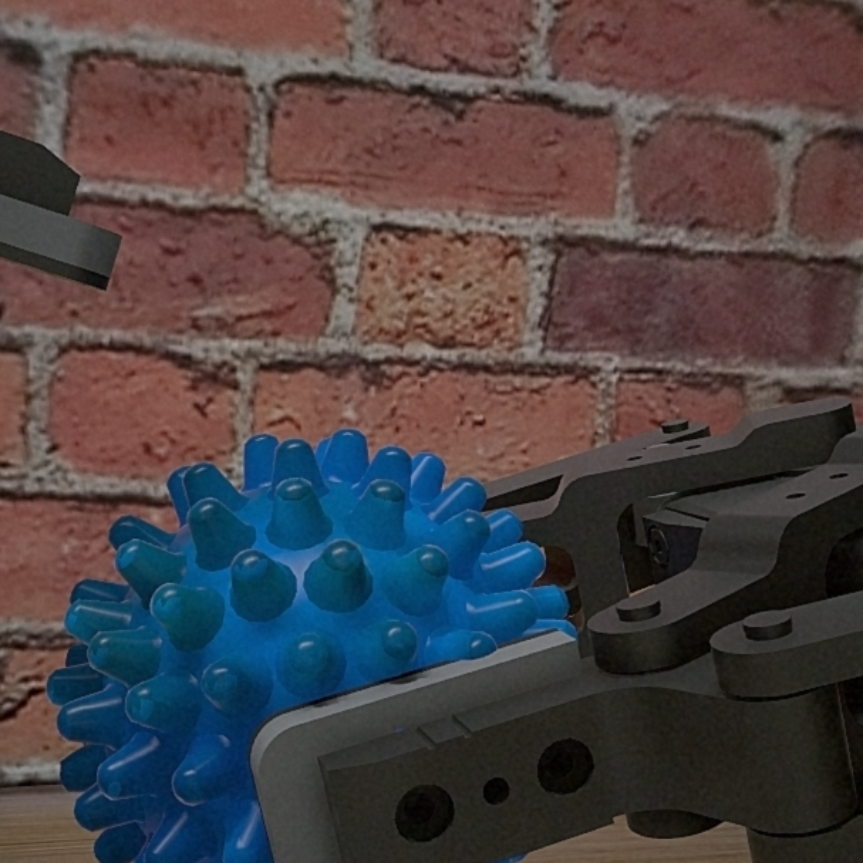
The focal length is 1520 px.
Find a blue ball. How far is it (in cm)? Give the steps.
Position in the image: (158, 664)
Endpoints: (84, 828), (461, 476)
Size in the image = √((461 − 84)² + (828 − 476)²) = 516 px
Physical size ≈ 6.2 cm
Depth = focal length × physical size / size in the image = 1520 × 6.2 / 516 = 18.3 cm
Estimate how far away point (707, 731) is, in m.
0.155
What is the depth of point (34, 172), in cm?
17.2
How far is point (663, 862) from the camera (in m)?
0.660
